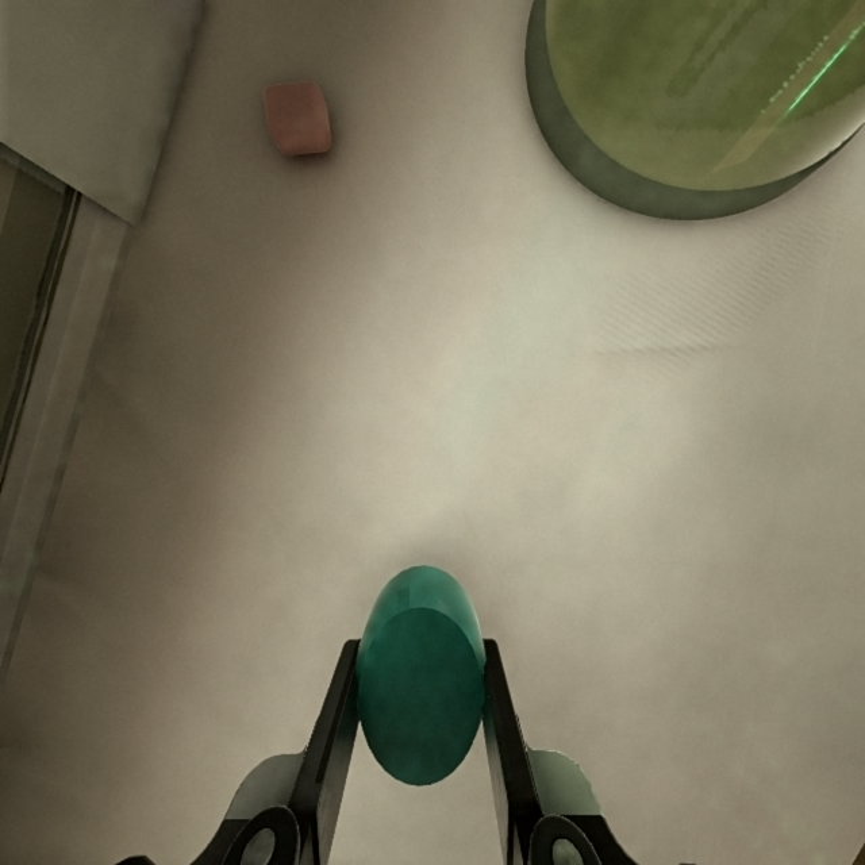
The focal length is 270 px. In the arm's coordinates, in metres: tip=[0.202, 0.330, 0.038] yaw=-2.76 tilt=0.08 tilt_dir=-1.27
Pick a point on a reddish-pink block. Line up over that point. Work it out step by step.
Reddish-pink block: pixel (300, 126)
Going straight down, the gripper lands at: (424, 589)
Gap right in the image ≈ -0.045 m
Gap up in the image ≈ 0.192 m
Image right, in the arm's axes = (cos(yaw), sin(yaw)) = (cos(-2.76), sin(-2.76)) = (-0.928, -0.372)
Image up, in the arm's axes = (-sin(yaw), cos(yaw)) = (0.372, -0.928)
Move = gap right * image right + gap up * image up = -0.045 * (-0.928, -0.372) + 0.192 * (0.372, -0.928) = (0.113, -0.161) m
Target = tip + move = (0.202, 0.330) + (0.113, -0.161) = (0.315, 0.169) m
Distance to move = sqrt(0.113^2 + (-0.161)^2) = 0.197 m
Already lined up (within 0.02 m)? 0.197 >= 0.02, so no
